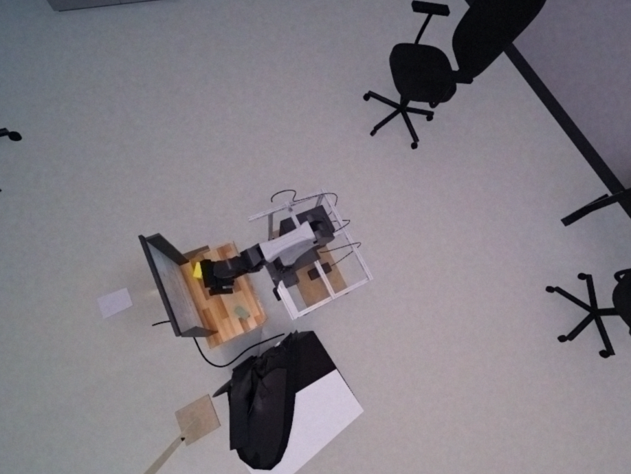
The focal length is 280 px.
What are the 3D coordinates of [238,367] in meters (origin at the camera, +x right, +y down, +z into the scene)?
(-0.309, 0.527, 1.116)

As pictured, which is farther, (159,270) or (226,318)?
(226,318)

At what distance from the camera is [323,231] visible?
933mm

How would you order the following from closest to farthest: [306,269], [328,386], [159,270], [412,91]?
1. [159,270]
2. [328,386]
3. [306,269]
4. [412,91]

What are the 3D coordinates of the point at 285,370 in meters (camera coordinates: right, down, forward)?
(-0.124, 0.554, 1.140)

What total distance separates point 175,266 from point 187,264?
85 mm

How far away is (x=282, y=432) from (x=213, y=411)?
620mm

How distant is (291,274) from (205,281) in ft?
1.410

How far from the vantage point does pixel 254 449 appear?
106.9 cm

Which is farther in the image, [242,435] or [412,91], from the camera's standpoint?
[412,91]

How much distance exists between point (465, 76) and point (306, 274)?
1550 millimetres

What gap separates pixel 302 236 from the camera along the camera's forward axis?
917 mm

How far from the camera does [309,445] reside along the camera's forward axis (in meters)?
1.116

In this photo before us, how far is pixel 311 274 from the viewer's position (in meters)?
1.647

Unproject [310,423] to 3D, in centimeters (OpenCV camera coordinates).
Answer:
(-2.2, 78.4, 114.3)

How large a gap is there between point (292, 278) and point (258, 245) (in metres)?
0.374

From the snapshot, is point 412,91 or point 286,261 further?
point 412,91

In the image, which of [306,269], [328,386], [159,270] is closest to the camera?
[159,270]

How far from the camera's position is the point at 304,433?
44.42 inches

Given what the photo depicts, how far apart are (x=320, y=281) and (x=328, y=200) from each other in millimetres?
512

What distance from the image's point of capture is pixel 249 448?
3.502 ft

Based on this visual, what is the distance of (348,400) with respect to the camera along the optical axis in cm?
119.3

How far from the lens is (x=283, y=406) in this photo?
1.111 m
